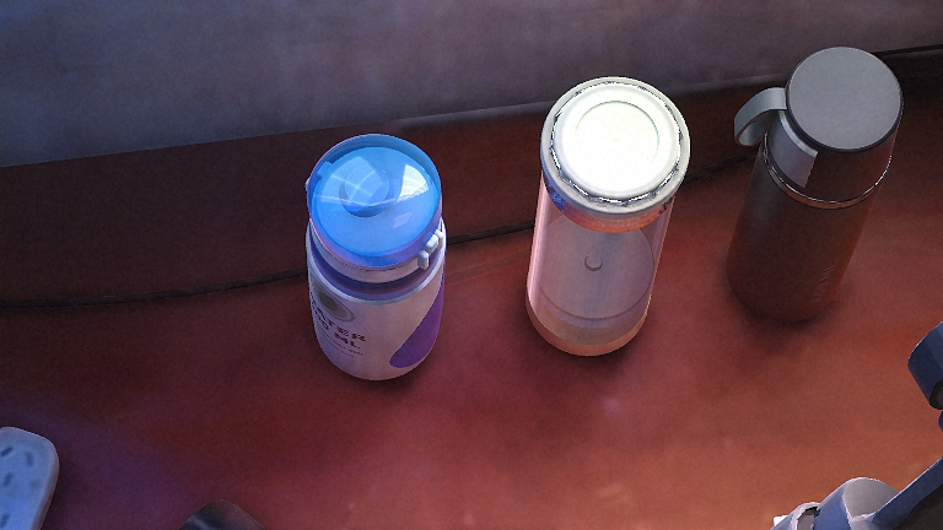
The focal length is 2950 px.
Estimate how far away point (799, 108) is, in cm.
142.1
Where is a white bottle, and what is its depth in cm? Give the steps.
Location: (376, 230)
Edge pixels: (306, 257), (445, 257)
Size in pixels = 445 - 306 = 139 px
Physical size ~ 7.0 cm
Distance = focal length * physical size / size in pixels = 2950 * 7.0 / 139 = 148.6 cm
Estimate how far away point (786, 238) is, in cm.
152.0
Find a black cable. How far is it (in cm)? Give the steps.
Location: (237, 285)
Edge pixels: (7, 307), (304, 275)
Size in pixels = sqrt((304 - 7)**2 + (307 - 275)**2) = 299 px
Physical size ~ 16.4 cm
Distance = focal length * physical size / size in pixels = 2950 * 16.4 / 299 = 161.8 cm
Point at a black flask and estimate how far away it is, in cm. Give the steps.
Location: (820, 238)
Edge pixels: (740, 210), (855, 245)
Size in pixels = sqrt((855 - 740)**2 + (245 - 210)**2) = 120 px
Physical size ~ 6.4 cm
Distance = focal length * physical size / size in pixels = 2950 * 6.4 / 120 = 157.3 cm
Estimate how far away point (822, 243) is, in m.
1.517
